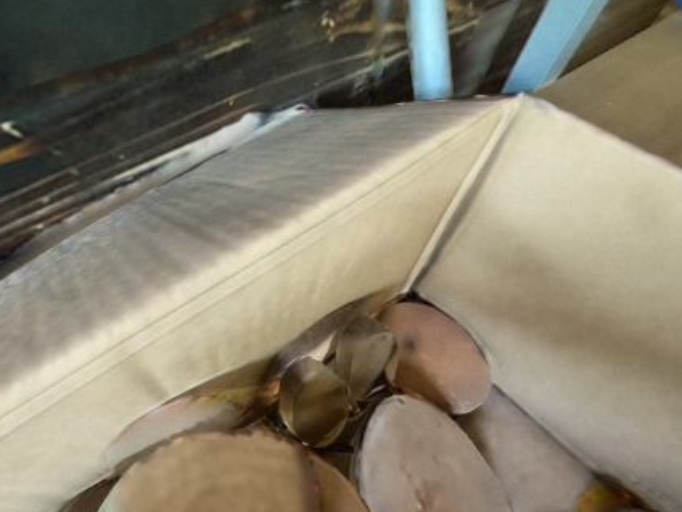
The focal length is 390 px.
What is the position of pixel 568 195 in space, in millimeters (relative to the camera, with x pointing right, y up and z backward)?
(75, 20, -174)

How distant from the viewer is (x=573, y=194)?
173 mm

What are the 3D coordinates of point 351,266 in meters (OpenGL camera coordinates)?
(0.000, -0.005, -0.160)

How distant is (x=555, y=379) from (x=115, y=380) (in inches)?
8.25

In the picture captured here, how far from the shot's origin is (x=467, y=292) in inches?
9.09

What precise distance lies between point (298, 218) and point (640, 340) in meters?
0.147

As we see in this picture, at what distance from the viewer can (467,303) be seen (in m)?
0.235

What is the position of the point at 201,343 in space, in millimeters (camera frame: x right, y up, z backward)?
(-43, -27, -109)

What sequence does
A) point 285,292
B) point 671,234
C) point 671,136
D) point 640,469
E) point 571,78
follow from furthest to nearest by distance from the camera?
point 571,78, point 671,136, point 640,469, point 671,234, point 285,292

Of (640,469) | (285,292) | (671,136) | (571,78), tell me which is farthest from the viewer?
(571,78)

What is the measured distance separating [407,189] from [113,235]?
111 millimetres

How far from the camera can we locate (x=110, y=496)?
91 mm

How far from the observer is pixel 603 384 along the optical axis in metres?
0.208

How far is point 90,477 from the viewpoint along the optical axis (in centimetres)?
12.0

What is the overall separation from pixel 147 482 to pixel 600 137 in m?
0.179

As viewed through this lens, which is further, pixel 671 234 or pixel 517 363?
pixel 517 363

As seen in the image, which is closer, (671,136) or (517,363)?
(517,363)

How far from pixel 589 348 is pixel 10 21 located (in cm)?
26.1

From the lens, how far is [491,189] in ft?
0.628

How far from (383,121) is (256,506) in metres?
0.152

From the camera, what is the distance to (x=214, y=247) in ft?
0.362

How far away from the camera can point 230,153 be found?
20.4cm
